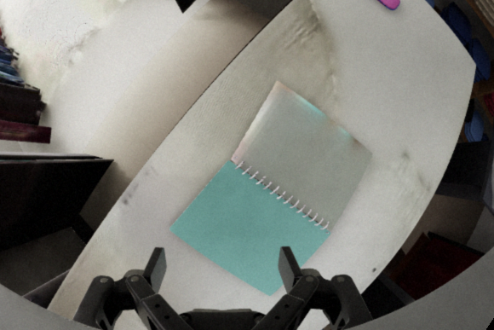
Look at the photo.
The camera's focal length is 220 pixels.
What's the distance from my viewpoint to the spiral notebook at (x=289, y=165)? Round it.
roughly 11 inches
What distance lies between the spot at (x=282, y=117) and the tips of the gripper? Round it.
roughly 7 inches
where's the spot at (x=265, y=126) from the tool tip, lateral vertical and depth
Round it.
right: 2 inches; up: 4 inches; forward: 5 inches
State the gripper-frame displacement from the fingertips to the spot at (x=313, y=157). Round it.
right: 5 inches; up: 2 inches; forward: 5 inches
How far laterally do the gripper fingers have to travel to be aligned with the spiral notebook? Round it.
right: 3 inches
